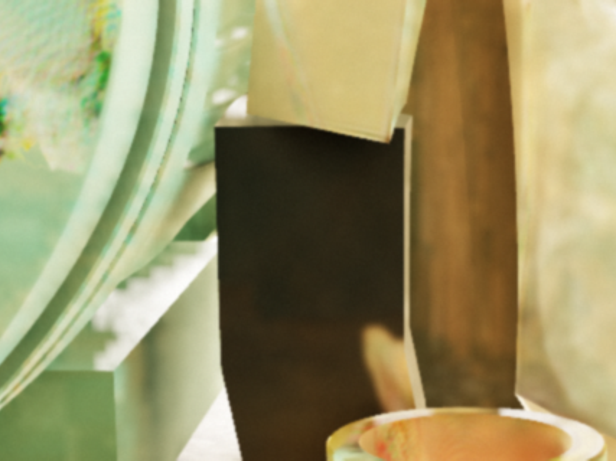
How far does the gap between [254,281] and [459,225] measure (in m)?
0.092

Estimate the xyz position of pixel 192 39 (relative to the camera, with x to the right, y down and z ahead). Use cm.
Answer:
(-2.0, -3.4, 39.4)

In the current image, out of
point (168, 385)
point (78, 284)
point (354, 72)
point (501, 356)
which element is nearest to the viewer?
point (78, 284)

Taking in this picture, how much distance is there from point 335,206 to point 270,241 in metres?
0.016

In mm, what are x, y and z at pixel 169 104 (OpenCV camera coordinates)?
(-24, -22, 385)

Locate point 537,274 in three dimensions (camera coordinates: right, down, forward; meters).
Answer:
(0.047, 0.009, 0.457)

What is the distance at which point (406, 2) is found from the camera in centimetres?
42.9

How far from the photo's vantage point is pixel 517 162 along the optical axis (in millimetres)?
460

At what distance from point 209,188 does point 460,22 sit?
3.60 inches

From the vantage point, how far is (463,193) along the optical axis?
518 mm

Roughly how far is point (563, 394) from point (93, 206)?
12.4 centimetres

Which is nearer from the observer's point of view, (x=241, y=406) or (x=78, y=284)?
(x=78, y=284)

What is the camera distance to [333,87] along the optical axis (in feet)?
1.426

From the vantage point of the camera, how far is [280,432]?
45.3cm

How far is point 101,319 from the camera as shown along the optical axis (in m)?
0.488

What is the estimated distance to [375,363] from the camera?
18.12 inches

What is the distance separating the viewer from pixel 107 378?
441 millimetres

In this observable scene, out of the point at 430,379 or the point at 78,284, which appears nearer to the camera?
the point at 78,284

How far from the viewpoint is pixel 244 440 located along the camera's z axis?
449mm

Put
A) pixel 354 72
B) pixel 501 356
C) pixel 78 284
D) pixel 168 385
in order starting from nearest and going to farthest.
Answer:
pixel 78 284
pixel 354 72
pixel 168 385
pixel 501 356

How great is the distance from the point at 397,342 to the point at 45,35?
0.140m

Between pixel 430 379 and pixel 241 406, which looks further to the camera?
pixel 430 379

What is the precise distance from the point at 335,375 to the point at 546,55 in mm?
77
